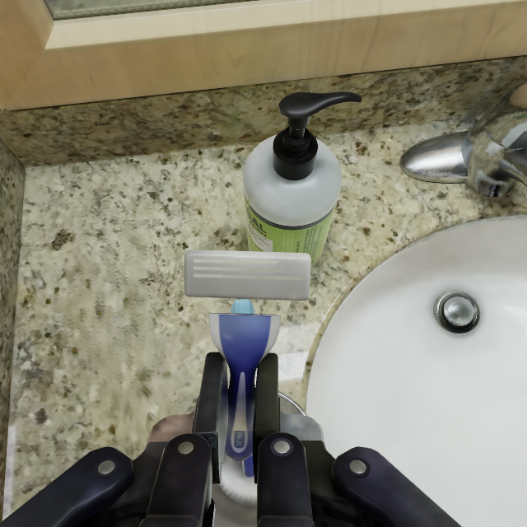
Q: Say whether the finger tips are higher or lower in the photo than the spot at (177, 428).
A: Higher
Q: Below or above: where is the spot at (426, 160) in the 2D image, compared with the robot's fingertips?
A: Above
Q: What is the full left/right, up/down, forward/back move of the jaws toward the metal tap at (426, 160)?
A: Right by 15.8 cm / up by 0.3 cm / forward by 29.9 cm
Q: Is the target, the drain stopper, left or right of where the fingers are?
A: Right
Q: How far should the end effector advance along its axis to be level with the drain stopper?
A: About 33.5 cm
